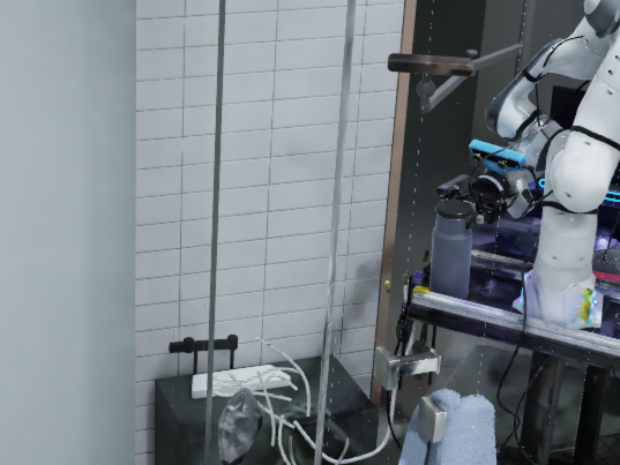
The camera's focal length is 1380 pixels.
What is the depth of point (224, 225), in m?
3.47
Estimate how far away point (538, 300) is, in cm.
286.5
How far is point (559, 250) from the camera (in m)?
2.80
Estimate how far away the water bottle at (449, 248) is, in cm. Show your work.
Actual span ~ 8.2 cm
Edge pixels: (431, 248), (471, 250)
Span in pixels = sqrt((471 - 431)**2 + (250 - 248)**2) = 40 px
Depth = focal length * actual span / span in pixels = 1380 * 8.2 / 40 = 282.9 cm
